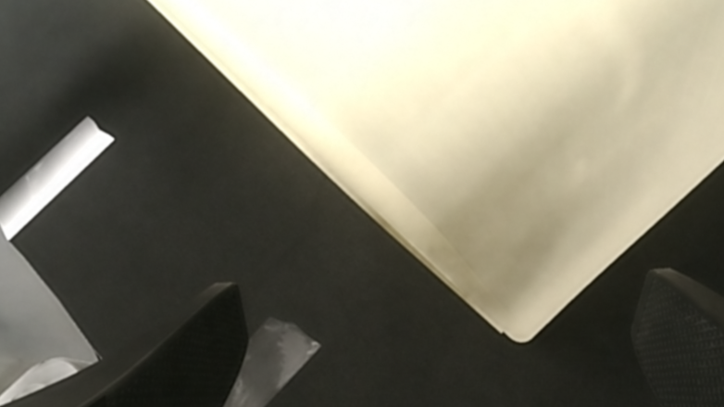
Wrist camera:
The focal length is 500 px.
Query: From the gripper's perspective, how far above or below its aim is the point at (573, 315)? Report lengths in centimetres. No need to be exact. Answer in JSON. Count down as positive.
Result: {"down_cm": 9}
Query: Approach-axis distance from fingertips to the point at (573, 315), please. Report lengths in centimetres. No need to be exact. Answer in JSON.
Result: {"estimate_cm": 12}
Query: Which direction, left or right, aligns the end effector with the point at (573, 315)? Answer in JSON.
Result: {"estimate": "right"}
